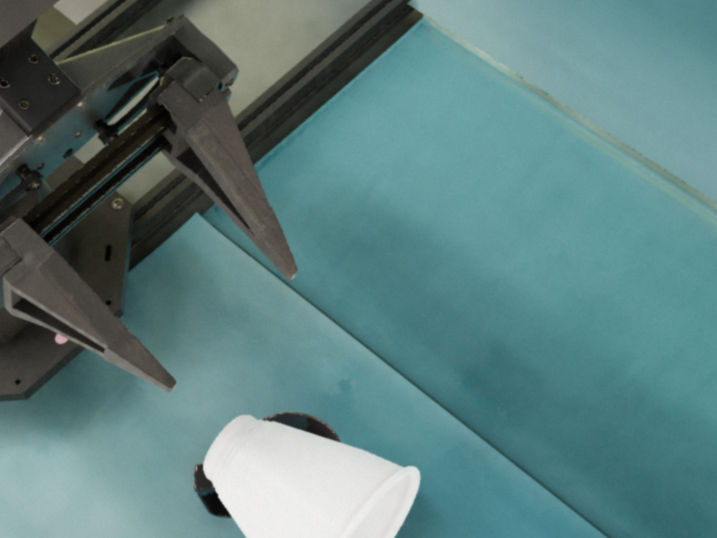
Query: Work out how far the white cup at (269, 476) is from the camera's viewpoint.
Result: roughly 709 mm
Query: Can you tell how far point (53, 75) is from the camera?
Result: roughly 667 mm
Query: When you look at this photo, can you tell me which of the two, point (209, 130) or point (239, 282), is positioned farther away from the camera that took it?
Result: point (239, 282)
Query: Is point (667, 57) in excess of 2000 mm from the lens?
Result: no
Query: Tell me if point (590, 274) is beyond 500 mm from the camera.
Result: yes
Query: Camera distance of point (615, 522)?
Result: roughly 1014 mm
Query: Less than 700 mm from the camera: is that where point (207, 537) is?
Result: no
